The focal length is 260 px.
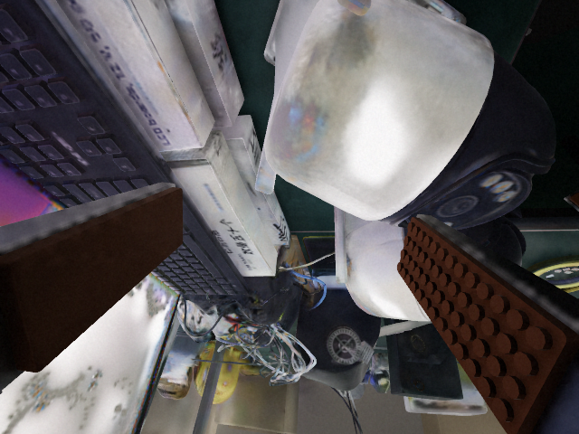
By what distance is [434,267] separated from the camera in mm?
66

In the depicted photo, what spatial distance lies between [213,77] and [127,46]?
66 mm

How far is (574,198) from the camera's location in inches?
6.04

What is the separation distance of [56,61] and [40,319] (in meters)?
0.202

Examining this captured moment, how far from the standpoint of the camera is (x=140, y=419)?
0.382m

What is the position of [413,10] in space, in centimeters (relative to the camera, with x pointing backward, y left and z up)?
(-11.1, -5.3, 8.8)

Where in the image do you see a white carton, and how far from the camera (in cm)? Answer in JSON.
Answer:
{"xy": [145, 37], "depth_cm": 16.4}

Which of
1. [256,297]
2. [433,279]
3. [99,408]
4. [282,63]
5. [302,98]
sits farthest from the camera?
[256,297]

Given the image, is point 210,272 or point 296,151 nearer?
point 296,151

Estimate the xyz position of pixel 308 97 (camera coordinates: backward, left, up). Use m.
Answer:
(-0.108, -0.008, 0.050)

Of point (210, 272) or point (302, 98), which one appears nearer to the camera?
point (302, 98)

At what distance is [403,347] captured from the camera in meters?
0.640

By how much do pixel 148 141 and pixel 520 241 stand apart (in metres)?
0.346

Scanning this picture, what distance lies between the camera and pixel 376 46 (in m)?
0.102

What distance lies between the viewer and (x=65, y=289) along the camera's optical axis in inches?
1.78

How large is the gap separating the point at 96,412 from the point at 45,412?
6.7 centimetres

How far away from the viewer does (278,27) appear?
0.699 ft

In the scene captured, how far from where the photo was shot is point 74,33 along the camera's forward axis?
0.526 feet
